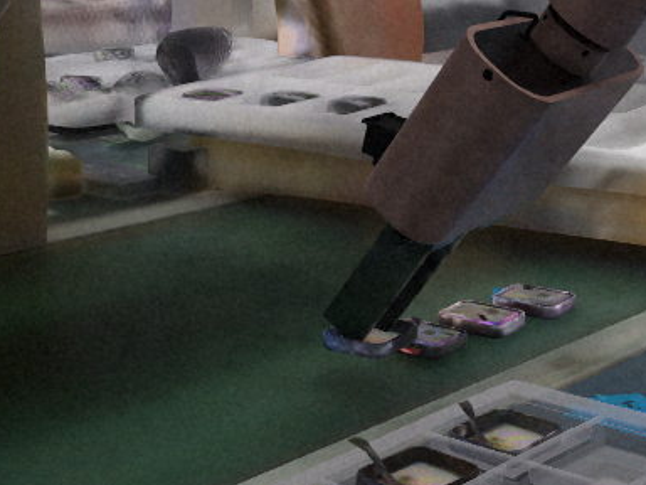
| Euclidean distance point 32,472 to the orange bag near 335,10 (cm) | 97.1 |
| depth offset the orange bag near 335,10 relative to point 280,143 (cm) | 41.8 |
| point 243,354 depth value (cm) | 86.3 |
| 3D dist point 641,357 to point 280,143 (cm) | 41.3 |
| far object point 127,34 vs point 641,357 | point 127,34 |
